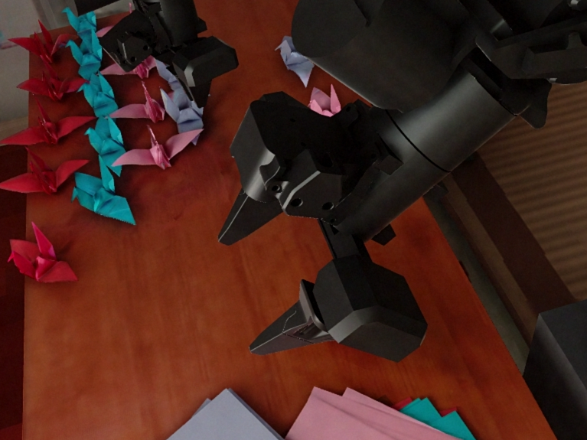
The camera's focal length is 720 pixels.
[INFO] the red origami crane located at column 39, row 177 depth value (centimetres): 90.8
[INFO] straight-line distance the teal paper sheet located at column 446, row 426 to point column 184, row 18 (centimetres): 49.7
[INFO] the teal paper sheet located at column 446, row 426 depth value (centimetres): 66.9
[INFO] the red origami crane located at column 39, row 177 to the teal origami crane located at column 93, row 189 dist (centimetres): 7.1
